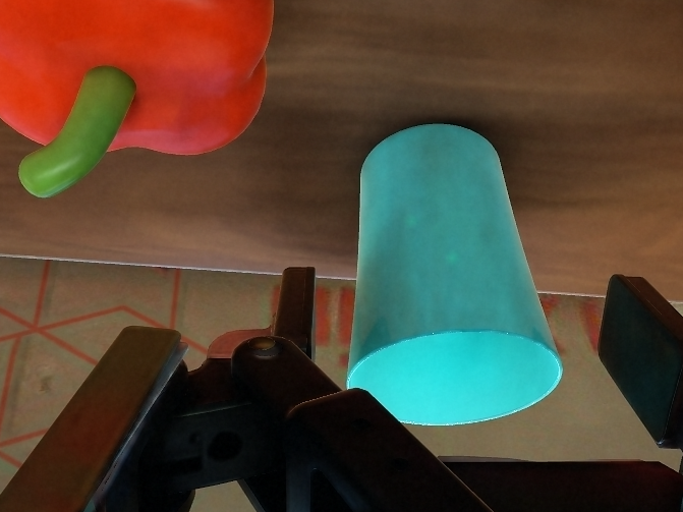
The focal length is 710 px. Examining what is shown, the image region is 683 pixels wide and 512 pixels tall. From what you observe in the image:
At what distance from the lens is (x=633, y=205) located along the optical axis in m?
0.215

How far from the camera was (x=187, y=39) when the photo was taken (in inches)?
3.84

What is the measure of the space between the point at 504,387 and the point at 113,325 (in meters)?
0.149

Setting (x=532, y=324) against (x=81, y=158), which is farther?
(x=532, y=324)

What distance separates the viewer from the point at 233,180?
0.204 meters

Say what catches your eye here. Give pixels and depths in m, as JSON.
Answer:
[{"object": "turquoise cup", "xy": [422, 216], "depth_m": 0.166}]

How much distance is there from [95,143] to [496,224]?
0.325ft

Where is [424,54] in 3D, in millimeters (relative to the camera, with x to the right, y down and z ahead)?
(20, -48, 168)

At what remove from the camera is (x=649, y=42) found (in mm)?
166

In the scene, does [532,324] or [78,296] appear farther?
[78,296]

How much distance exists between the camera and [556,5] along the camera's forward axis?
15.8cm

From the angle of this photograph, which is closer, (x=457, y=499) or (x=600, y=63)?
(x=457, y=499)

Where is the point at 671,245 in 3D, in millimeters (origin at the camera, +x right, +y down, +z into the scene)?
(107, -3, 232)

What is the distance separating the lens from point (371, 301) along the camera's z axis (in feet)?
0.527

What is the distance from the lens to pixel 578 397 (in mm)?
267

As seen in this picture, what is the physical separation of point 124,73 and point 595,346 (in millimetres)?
226

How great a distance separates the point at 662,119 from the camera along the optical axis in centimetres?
18.6

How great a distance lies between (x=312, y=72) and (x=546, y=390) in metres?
0.094
